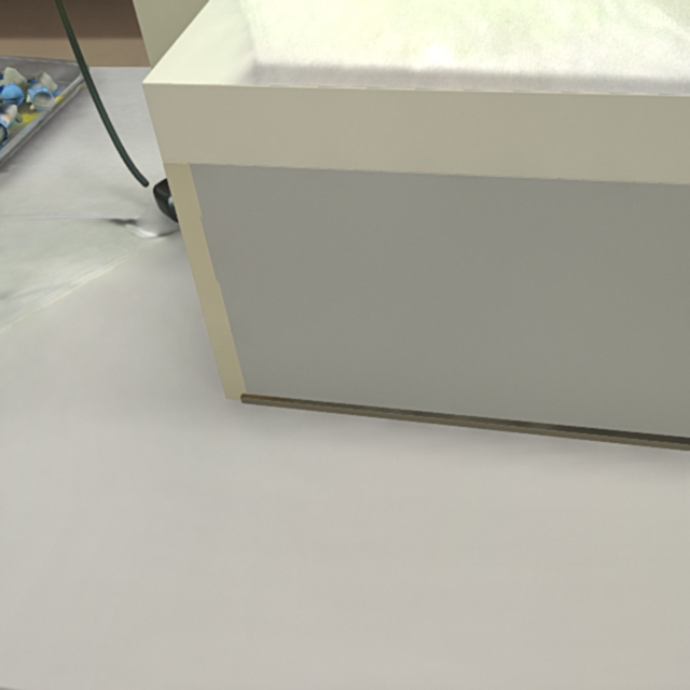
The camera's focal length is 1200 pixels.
depth diff the dark cable @ (x=105, y=118) - the point at (x=532, y=331) (meters): 0.346
the dark cable @ (x=105, y=118) / the point at (x=528, y=183) distance (meters): 0.559
depth of the point at (x=293, y=288) (meters): 0.847
the point at (x=532, y=331) / the point at (x=672, y=210) distance (meters): 0.136
